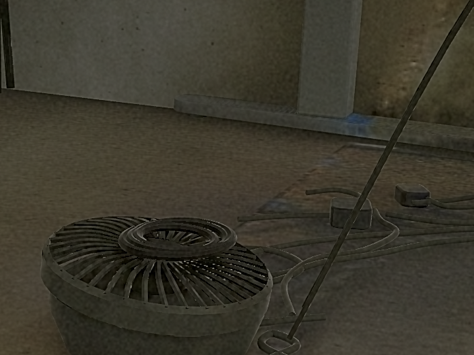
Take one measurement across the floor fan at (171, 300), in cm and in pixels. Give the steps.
True size ≈ 19.1 cm
Edge pixels: (45, 286), (266, 312)
Size in the image = √((266 − 45)² + (312 − 286)²) = 223 px
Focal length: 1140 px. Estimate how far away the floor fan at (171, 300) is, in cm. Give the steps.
Depth = focal length × true size ÷ size in the image = 1140 × 19.1 ÷ 223 = 97.6 cm
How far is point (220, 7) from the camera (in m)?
1.878
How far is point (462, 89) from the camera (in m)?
1.741
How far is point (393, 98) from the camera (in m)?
1.794
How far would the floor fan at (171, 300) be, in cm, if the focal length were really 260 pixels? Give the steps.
Depth = focal length × true size ÷ size in the image = 260 × 19.1 ÷ 223 = 22.3 cm
